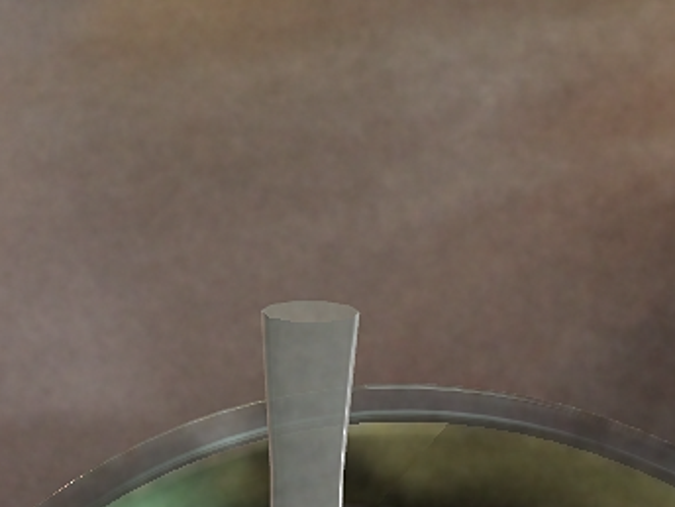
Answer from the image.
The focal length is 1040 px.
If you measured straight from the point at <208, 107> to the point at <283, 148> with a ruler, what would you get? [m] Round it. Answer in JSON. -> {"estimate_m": 0.02}
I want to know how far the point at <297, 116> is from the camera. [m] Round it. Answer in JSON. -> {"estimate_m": 0.21}
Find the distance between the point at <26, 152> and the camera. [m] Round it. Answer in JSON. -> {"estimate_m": 0.20}
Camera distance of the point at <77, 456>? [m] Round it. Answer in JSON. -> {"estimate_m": 0.18}
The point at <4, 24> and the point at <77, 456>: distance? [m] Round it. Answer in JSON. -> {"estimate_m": 0.09}
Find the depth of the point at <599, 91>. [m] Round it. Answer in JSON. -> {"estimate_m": 0.22}
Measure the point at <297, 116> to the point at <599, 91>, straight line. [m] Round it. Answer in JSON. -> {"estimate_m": 0.06}
